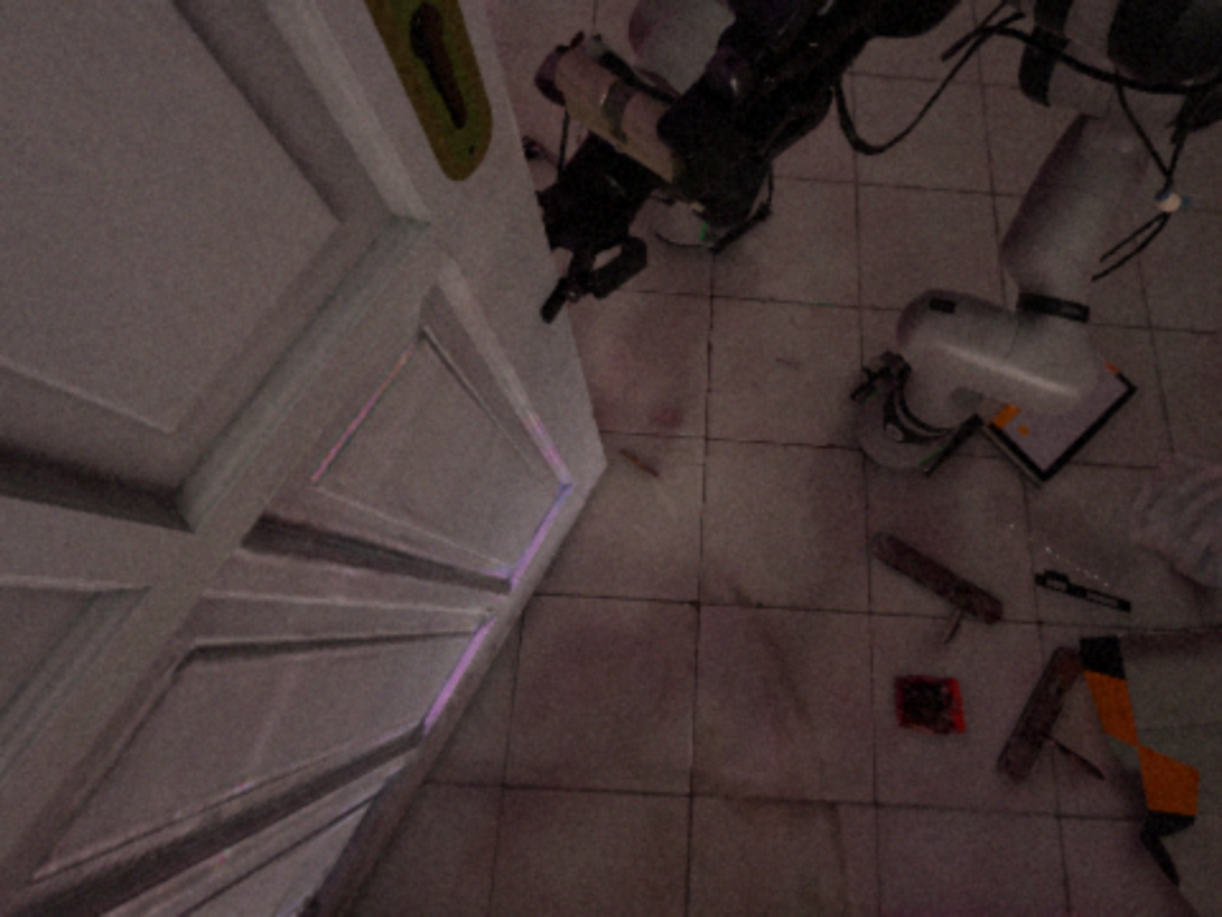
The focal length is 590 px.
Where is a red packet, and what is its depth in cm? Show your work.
Position in the image: (925, 696)
Edges: (894, 705), (961, 705)
Size in the image = 961 - 894 = 67 px
True size ~ 11.6 cm
Distance = focal length * true size / size in the image = 590 * 11.6 / 67 = 102.1 cm
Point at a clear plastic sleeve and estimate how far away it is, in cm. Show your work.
Position in the image: (1093, 548)
Edges: (990, 490), (1130, 576)
Size in the image = sqrt((1130 - 990)**2 + (576 - 490)**2) = 164 px
True size ~ 28.6 cm
Distance = focal length * true size / size in the image = 590 * 28.6 / 164 = 102.9 cm
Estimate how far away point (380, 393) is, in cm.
36.4
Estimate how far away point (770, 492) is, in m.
1.097
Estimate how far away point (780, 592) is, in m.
1.050
